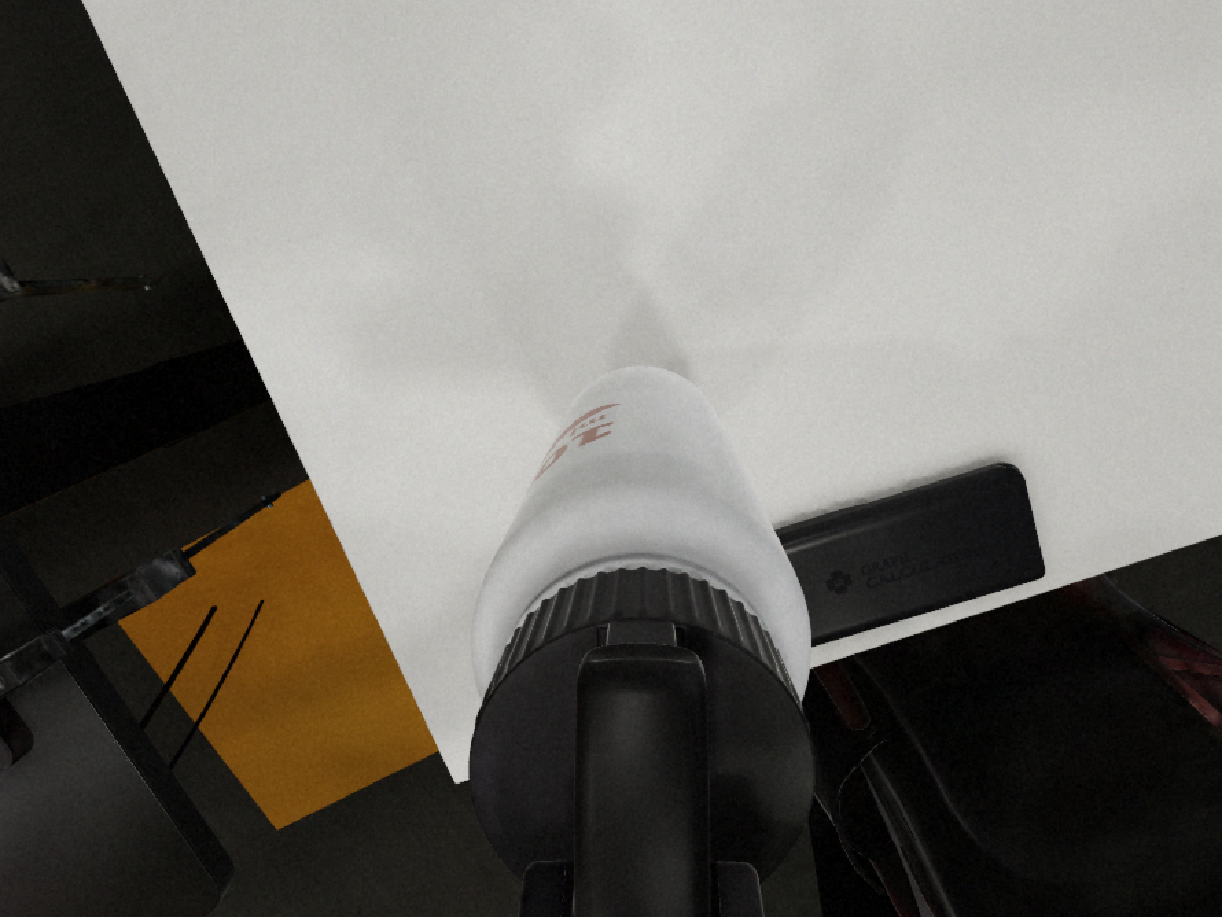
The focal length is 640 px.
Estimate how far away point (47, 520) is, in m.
1.195
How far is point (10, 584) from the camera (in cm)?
35.2
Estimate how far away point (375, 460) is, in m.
0.430
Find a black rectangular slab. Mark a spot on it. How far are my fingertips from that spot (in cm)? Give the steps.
Where the fingertips would meet: pixel (639, 912), depth: about 10.0 cm
Black rectangular slab: pixel (935, 566), depth: about 42.5 cm
Forward = object depth - fingertip depth = 42.5 - 10.0 = 32.5 cm
Right of the fingertips: about 20.0 cm
Down from the fingertips: about 4.3 cm
Straight-line distance = sqrt(forward^2 + right^2 + down^2) = sqrt(32.5^2 + 20.0^2 + 4.3^2) = 38.4 cm
